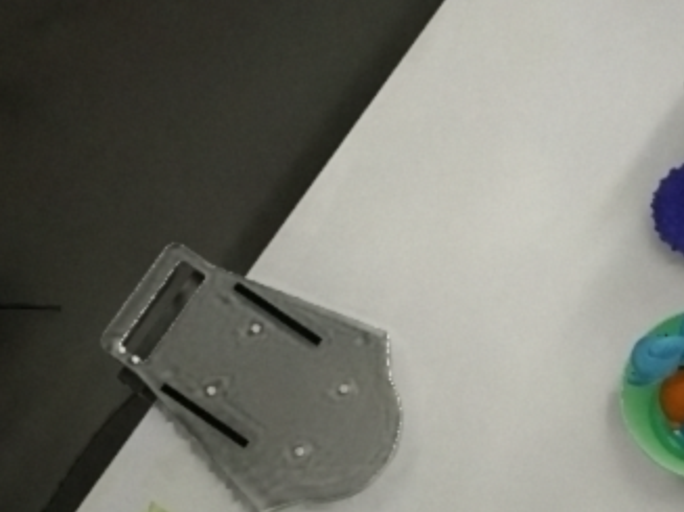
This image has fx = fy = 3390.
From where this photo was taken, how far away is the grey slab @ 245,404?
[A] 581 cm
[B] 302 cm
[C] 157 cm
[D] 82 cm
B
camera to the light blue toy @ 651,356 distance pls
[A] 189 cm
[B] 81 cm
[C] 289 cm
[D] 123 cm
C
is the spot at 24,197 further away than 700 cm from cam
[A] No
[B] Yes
A
